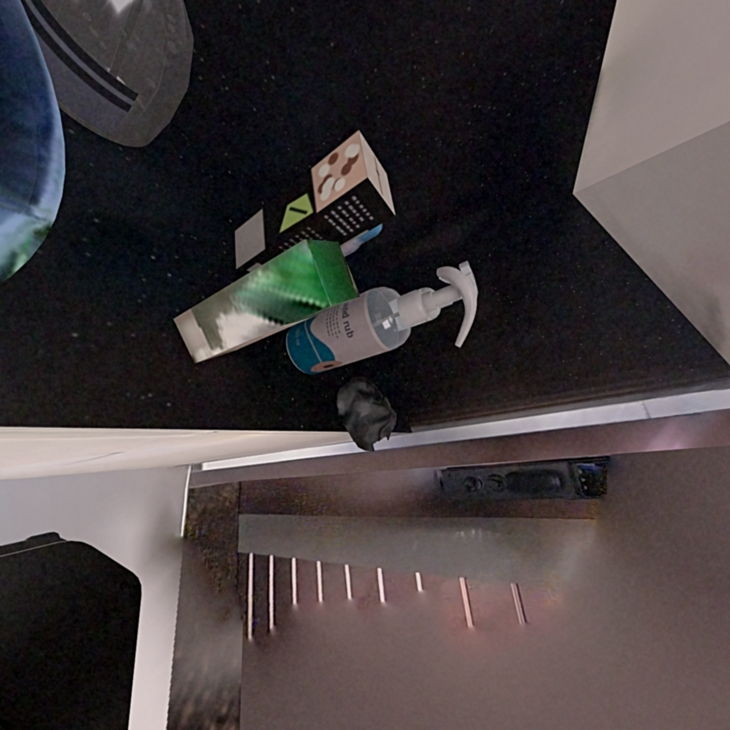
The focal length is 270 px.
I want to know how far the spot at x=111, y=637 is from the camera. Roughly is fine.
The distance from the camera to the spot at x=111, y=637 is 48cm.

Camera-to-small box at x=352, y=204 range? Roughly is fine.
The small box at x=352, y=204 has a depth from the camera of 22cm.

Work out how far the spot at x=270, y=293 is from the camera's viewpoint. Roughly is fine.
The camera is separated from the spot at x=270, y=293 by 17cm.

